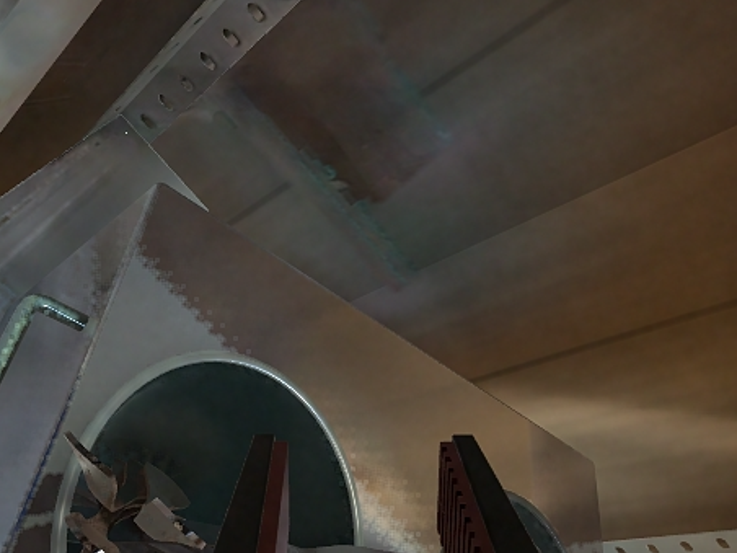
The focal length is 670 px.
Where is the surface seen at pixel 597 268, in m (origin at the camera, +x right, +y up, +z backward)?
(0.137, 0.006, -0.415)

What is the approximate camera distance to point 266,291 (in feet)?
0.897

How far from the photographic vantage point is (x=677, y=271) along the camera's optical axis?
0.399m

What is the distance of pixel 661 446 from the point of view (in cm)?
48.7

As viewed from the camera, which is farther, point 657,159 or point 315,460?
point 657,159

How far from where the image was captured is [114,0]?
1.351ft

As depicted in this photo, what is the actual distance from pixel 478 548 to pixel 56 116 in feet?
1.586

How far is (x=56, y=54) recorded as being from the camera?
447mm

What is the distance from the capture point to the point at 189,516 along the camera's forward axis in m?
0.311

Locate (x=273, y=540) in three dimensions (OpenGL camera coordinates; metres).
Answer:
(-0.016, -0.045, -0.116)

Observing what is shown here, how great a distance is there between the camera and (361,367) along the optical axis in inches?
11.76

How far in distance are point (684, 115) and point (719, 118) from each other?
0.052 ft

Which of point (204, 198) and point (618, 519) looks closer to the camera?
point (204, 198)

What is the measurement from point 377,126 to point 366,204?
5.9 centimetres

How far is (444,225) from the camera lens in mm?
434

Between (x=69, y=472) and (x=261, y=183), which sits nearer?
(x=69, y=472)

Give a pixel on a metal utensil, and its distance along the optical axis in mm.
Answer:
(165, 501), 259 mm

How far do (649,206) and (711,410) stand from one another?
0.158m

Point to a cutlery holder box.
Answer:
[105,315]
